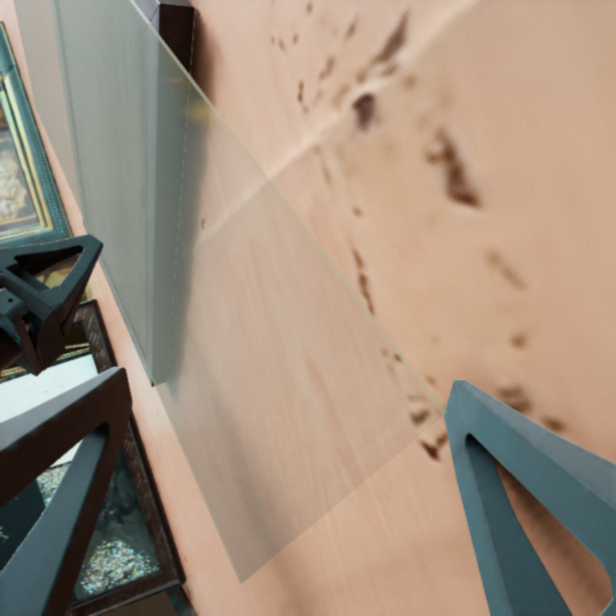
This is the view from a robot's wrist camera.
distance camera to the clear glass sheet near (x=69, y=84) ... 15in
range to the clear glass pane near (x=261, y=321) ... 7in
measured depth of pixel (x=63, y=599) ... 4in
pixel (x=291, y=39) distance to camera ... 6in
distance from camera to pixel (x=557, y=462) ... 3in
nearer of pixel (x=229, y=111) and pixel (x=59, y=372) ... pixel (x=229, y=111)
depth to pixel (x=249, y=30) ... 6in
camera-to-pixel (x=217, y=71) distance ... 8in
